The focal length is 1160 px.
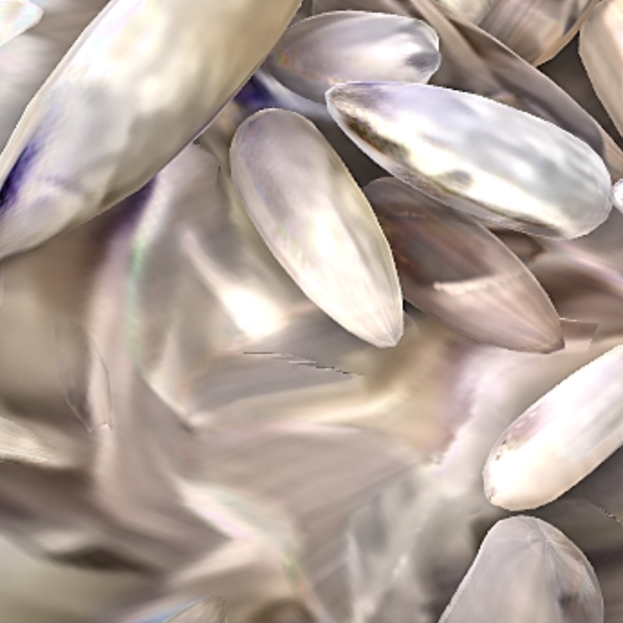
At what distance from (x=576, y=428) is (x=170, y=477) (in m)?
0.183

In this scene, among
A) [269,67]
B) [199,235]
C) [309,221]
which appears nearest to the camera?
[309,221]

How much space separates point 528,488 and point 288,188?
0.604ft

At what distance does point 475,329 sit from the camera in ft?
1.925

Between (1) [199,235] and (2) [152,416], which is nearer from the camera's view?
(2) [152,416]

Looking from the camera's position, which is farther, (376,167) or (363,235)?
(376,167)

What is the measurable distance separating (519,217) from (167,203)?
17.8 centimetres

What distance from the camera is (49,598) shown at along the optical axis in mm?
509

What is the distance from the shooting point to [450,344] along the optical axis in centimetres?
59.7

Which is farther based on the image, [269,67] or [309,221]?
[269,67]

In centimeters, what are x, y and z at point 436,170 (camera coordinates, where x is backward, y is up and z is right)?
(-57.4, 7.0, 6.2)

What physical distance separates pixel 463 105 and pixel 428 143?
0.088 feet

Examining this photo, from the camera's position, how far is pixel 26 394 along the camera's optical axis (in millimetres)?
547

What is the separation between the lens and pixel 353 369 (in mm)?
565

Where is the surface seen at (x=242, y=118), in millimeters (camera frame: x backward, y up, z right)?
(-632, 105, -37)

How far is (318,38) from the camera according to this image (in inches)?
24.12

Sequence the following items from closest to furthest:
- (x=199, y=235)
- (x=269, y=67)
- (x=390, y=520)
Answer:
(x=390, y=520) < (x=199, y=235) < (x=269, y=67)

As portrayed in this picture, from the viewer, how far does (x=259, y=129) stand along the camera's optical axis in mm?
592

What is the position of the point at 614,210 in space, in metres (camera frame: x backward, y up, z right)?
(-0.613, 0.054, 0.163)

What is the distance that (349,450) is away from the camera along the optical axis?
53.2cm

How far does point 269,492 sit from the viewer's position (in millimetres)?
524

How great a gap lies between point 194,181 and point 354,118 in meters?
0.089

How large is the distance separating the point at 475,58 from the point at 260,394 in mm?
223
